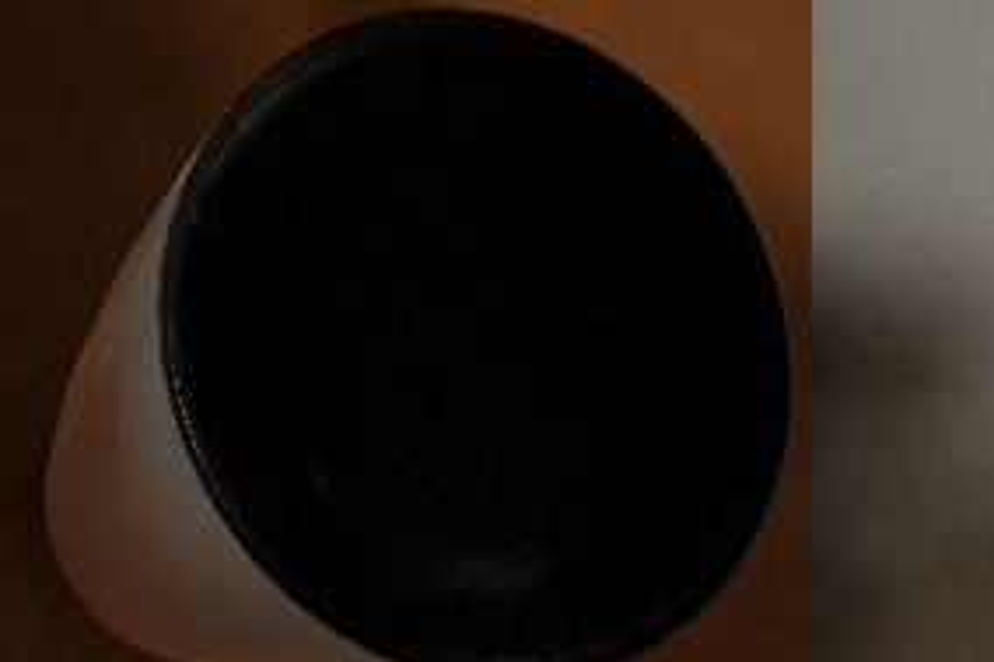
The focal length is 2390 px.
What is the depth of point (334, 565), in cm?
43.1
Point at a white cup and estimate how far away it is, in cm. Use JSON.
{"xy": [481, 331], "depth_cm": 39.0}
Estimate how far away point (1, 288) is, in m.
0.42
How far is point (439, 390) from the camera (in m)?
0.41
